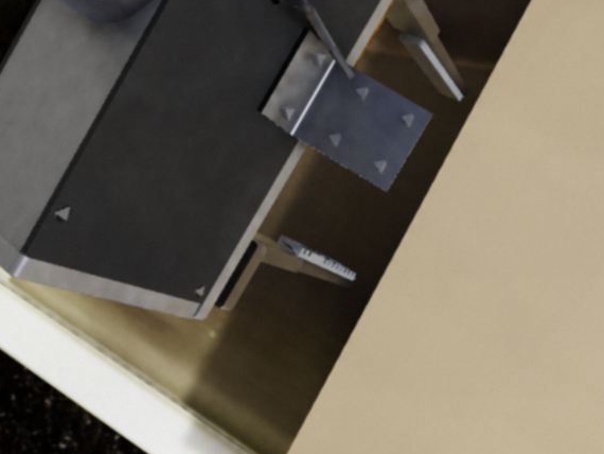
pixel (269, 94) camera depth: 0.216m
camera depth of pixel (529, 227): 0.320m
pixel (439, 175) depth estimate: 0.334m
